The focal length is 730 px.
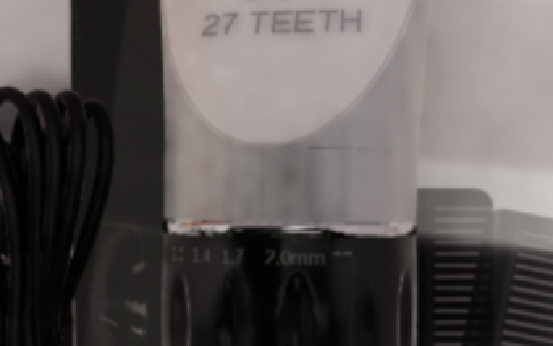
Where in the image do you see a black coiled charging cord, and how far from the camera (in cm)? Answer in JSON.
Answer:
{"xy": [55, 164], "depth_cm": 13.7}

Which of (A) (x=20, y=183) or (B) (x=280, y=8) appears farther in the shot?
(A) (x=20, y=183)

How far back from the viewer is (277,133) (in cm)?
8.9

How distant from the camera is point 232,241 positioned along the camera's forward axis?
0.090 m

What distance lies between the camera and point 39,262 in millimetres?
140

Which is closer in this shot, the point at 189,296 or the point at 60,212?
the point at 189,296

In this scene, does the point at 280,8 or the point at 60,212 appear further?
the point at 60,212

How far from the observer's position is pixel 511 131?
152 mm

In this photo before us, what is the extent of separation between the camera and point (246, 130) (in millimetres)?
90

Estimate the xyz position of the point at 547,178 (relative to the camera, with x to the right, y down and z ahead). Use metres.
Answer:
(0.057, 0.001, 0.151)

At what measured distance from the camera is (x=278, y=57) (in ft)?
0.310

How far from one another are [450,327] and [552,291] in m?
0.023

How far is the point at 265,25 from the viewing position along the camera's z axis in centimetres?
9.7

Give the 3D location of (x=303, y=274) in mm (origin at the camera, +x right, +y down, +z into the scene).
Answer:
(3, 12, 87)

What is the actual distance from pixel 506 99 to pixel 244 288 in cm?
8.8

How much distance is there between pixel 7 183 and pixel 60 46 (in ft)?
0.110

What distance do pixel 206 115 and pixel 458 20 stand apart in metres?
0.080

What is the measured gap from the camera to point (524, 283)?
150 mm
